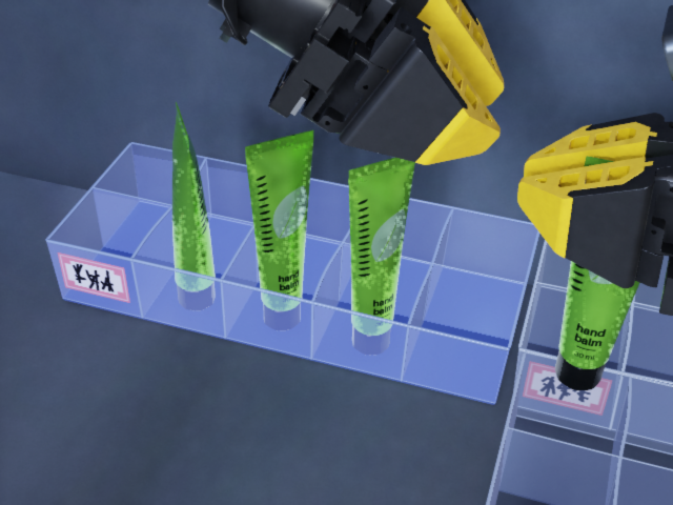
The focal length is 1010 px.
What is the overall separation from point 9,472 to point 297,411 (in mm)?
177

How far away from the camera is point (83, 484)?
1.943ft

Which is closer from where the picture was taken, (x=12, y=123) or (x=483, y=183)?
(x=483, y=183)

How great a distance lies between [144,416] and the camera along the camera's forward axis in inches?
24.97

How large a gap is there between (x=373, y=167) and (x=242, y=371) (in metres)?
0.171

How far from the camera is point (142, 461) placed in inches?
23.88

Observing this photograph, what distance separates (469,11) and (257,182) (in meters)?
0.182

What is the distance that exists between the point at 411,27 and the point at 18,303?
405mm

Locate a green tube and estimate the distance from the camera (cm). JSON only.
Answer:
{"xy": [187, 189], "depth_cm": 63.2}

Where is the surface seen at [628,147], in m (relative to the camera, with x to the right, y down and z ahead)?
(0.140, -0.050, 0.481)

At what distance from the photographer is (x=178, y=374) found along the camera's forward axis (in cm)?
66.3

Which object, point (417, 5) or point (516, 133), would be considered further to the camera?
point (516, 133)

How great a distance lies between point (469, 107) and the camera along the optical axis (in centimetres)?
43.9

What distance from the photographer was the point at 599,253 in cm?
47.5

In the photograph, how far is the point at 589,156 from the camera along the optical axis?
1.613 feet

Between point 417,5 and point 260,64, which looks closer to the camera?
point 417,5

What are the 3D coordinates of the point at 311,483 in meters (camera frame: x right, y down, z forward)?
(-0.015, 0.137, 0.597)

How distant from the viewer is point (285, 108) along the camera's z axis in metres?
0.441
